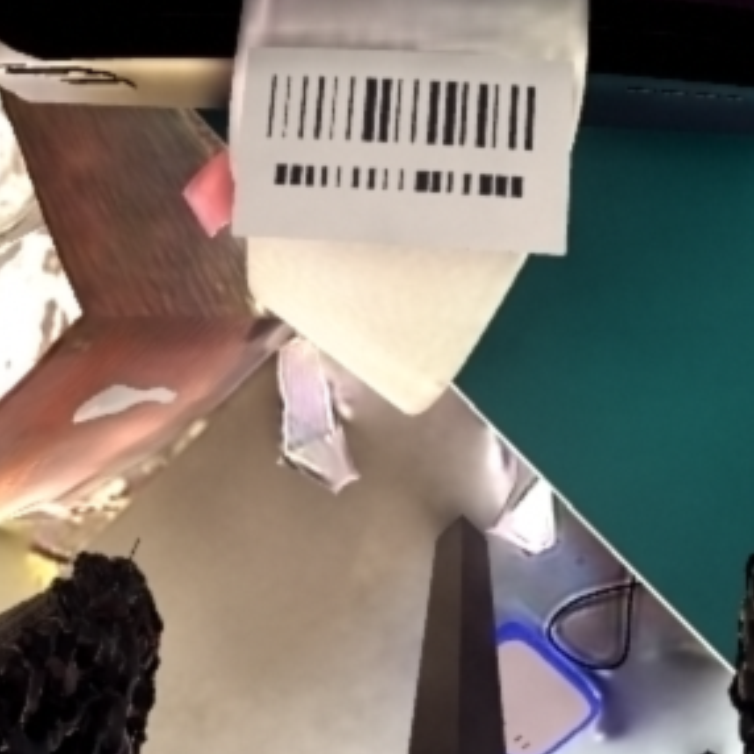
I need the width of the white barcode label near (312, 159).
3 cm
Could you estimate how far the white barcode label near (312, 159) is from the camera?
14 cm
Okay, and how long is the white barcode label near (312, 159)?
6 cm
